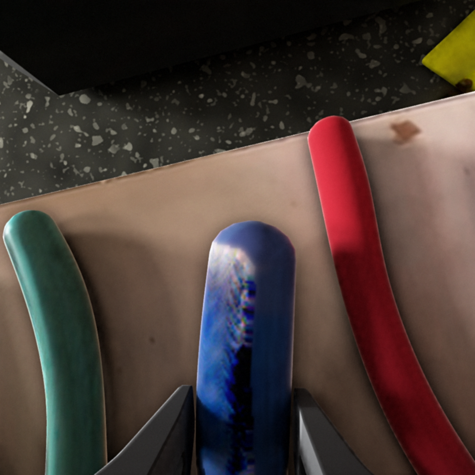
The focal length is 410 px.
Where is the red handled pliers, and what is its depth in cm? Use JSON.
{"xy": [423, 425], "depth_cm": 9.7}
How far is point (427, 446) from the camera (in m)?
0.096
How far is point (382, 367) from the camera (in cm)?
10.0
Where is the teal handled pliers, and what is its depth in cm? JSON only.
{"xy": [54, 271], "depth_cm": 10.8}
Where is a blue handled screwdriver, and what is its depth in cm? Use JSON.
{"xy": [233, 432], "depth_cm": 8.7}
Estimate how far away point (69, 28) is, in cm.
39.1
